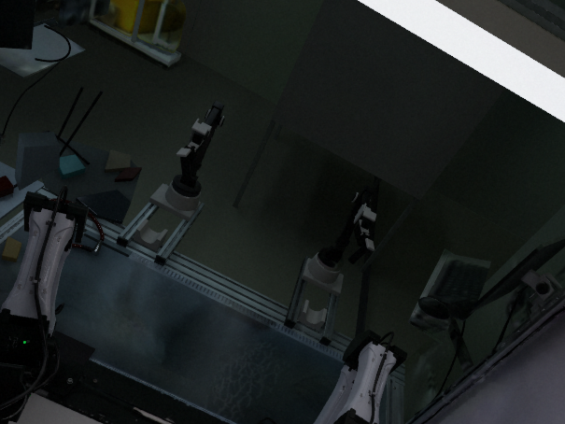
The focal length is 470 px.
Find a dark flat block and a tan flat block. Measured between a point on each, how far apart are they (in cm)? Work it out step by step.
Dark flat block: pixel (112, 201), depth ≈ 147.2 cm
Tan flat block: pixel (114, 159), depth ≈ 161.5 cm
Difference across the image ≈ 17.3 cm
Depth difference = 161.5 − 147.2 = 14.3 cm
Total distance = √(difference across the image² + depth difference²) = √(17.3² + 14.3²) = 22.4 cm
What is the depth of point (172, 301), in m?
1.31
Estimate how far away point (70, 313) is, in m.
1.15
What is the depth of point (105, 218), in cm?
141.3
